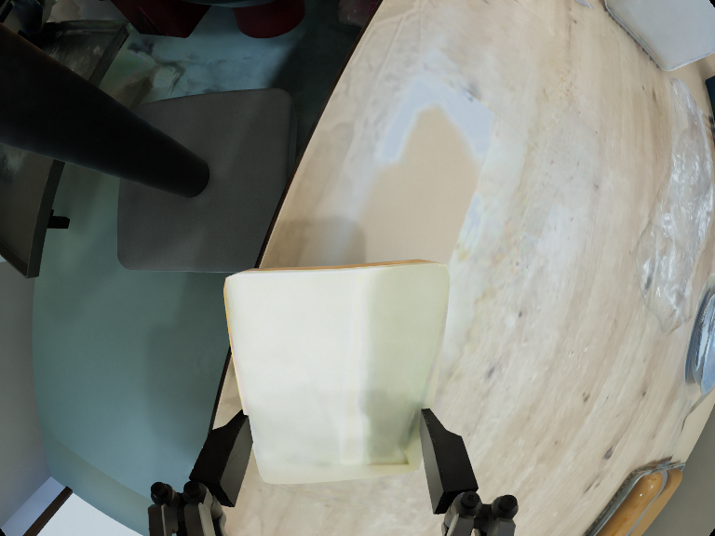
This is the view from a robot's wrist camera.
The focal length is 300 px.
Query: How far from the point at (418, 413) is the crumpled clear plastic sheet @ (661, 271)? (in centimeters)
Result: 37.0 centimetres.
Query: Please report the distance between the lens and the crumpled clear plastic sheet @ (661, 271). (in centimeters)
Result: 24.2 centimetres.
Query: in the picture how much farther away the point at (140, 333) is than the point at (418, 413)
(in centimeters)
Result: 91.8 centimetres.
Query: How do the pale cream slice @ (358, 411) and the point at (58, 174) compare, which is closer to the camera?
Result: The pale cream slice @ (358, 411).
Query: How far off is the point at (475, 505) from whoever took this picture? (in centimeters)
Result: 7.1 centimetres.
